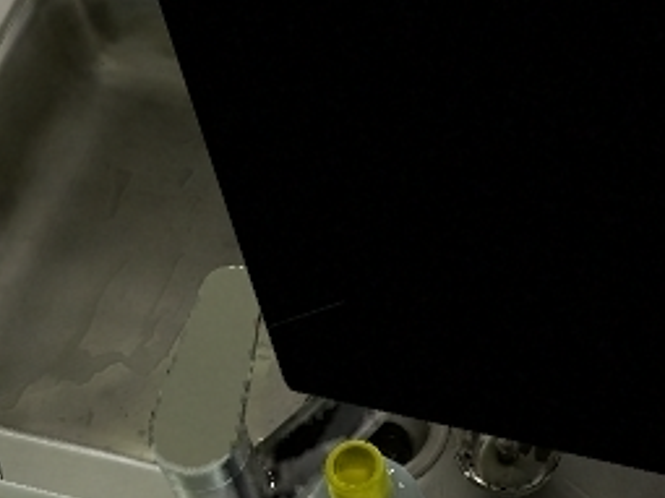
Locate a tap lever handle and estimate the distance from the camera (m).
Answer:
(186, 444), 0.991 m

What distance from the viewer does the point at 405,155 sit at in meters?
0.60

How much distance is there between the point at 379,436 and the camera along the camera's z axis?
4.624 feet

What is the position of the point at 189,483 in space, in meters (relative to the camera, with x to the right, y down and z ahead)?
(-0.079, 0.129, 0.994)

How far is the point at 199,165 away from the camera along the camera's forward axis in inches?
59.10

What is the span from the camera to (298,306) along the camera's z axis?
710 millimetres

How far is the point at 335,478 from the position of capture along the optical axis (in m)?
0.94

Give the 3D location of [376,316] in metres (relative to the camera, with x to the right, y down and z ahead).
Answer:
(0.017, 0.026, 0.696)

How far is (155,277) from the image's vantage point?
4.749 ft

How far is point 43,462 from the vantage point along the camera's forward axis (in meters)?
1.20

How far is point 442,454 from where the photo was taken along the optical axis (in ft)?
4.37
